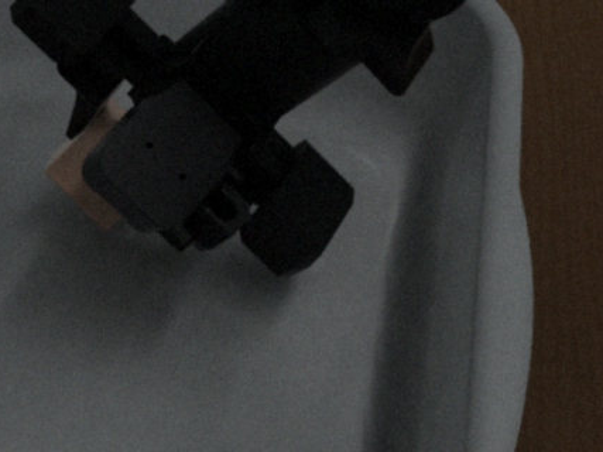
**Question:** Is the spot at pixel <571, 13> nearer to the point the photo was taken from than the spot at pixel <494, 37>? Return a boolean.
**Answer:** false

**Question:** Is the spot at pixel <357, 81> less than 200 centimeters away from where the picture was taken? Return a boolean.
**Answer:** true

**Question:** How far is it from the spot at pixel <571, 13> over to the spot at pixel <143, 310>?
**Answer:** 42.2 centimeters

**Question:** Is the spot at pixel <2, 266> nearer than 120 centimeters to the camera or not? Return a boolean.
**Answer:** true

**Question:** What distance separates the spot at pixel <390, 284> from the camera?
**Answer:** 72.1 centimeters

